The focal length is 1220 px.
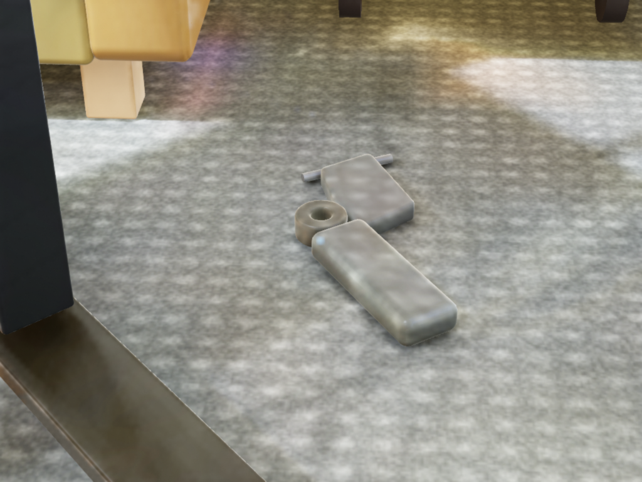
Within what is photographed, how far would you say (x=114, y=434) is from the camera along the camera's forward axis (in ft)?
2.372

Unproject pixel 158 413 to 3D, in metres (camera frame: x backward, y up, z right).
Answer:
(-0.738, -0.104, -0.098)

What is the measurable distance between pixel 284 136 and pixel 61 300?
16.24 inches

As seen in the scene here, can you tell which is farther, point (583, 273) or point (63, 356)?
point (583, 273)

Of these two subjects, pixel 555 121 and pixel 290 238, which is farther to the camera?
pixel 555 121

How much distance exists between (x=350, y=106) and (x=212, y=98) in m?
0.139

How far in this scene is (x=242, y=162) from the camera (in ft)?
3.690

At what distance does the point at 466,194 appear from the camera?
108.1 centimetres

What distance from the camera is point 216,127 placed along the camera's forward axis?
1.179m

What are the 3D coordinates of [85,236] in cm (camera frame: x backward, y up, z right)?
(-102.6, 0.3, -19.8)

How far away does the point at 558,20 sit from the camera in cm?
137.8

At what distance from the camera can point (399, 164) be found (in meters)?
1.122

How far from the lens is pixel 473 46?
4.341 ft

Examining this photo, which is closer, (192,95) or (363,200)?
(363,200)

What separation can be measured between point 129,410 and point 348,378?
19.6cm

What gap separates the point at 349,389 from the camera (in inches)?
34.29

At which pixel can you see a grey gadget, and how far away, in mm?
[369, 215], 1021 mm

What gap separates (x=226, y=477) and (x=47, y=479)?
164 mm
